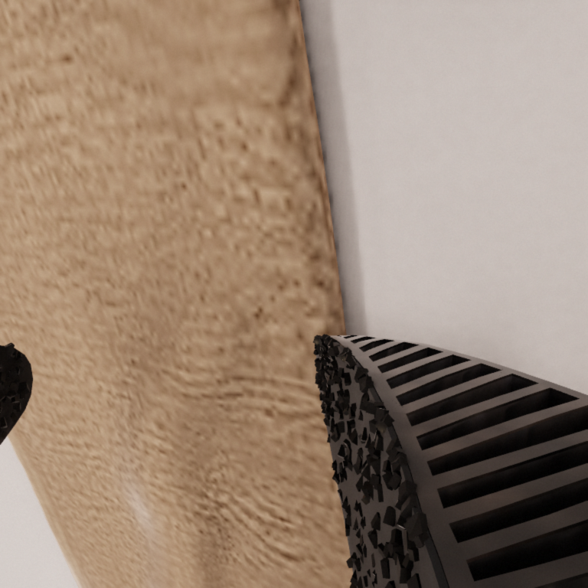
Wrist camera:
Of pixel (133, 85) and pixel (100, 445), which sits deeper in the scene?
Farther: pixel (100, 445)
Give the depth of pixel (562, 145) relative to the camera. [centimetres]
Depth: 8.9 centimeters.
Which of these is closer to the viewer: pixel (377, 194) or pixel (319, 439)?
Pretty sure it's pixel (377, 194).
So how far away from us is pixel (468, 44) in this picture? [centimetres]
8.9 centimeters from the camera.
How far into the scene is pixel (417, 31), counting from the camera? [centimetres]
Pixel (417, 31) sits about 9.2 centimeters away.
